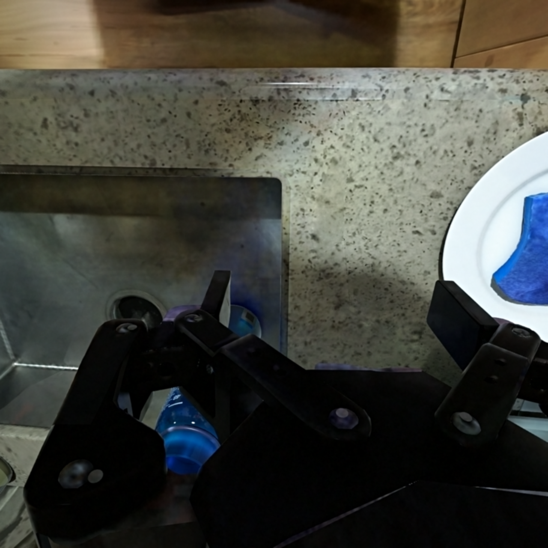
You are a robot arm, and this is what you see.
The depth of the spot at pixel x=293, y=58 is 107 cm.
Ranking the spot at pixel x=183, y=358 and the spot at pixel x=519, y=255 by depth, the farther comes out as the spot at pixel x=519, y=255.
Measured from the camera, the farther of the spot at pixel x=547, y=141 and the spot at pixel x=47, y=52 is the spot at pixel x=47, y=52.
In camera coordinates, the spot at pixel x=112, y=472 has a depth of 7 cm.
